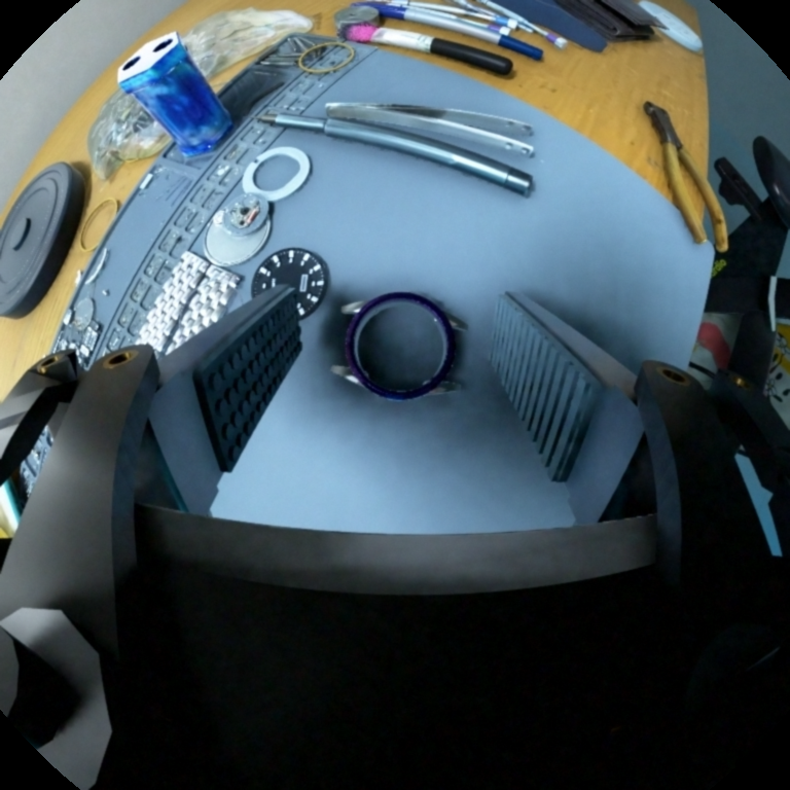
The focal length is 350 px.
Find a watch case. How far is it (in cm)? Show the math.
Pixel: (447, 322)
Edges: (345, 339), (455, 353)
Size in the image = sqrt((455 - 345)^2 + (353 - 339)^2) = 111 px
True size: about 3.8 cm
Distance = focal length * true size / size in the image = 350 * 3.8 / 111 = 12.0 cm
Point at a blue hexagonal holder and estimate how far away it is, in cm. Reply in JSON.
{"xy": [166, 81], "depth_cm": 7.8}
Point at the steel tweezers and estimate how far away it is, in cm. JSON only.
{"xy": [416, 119], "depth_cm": 12.5}
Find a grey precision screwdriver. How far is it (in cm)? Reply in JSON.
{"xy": [456, 162], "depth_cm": 12.2}
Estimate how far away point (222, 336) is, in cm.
6.1
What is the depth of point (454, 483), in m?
0.128
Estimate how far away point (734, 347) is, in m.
0.315
